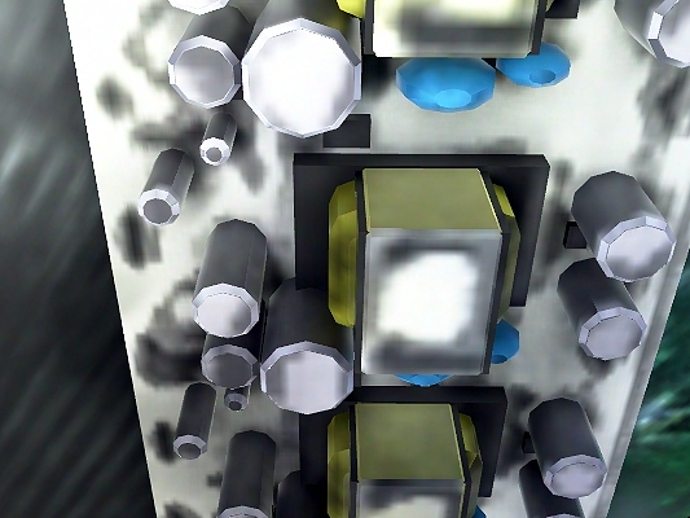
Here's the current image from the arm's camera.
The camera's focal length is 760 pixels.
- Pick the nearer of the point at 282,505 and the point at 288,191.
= point at 288,191
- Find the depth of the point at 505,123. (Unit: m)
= 0.081
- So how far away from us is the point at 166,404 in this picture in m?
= 0.102
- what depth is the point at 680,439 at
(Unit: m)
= 0.114
